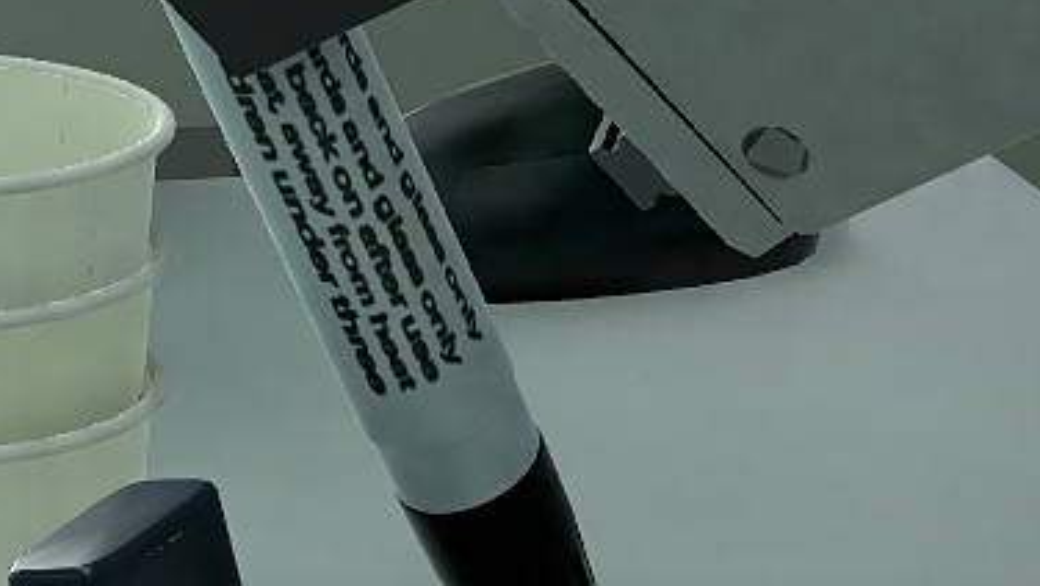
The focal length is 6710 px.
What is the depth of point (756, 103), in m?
0.532
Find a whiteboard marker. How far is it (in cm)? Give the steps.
Location: (344, 139)
Endpoints: (285, 266), (436, 195)
Apparent size = sqrt((436 - 285)^2 + (266 - 195)^2) = 167 px
Physical size ≈ 1.6 cm
Distance from the camera = focal length * physical size / apparent size = 6710 * 1.6 / 167 = 64.3 cm
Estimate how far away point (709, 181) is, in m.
0.539
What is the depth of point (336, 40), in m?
0.646
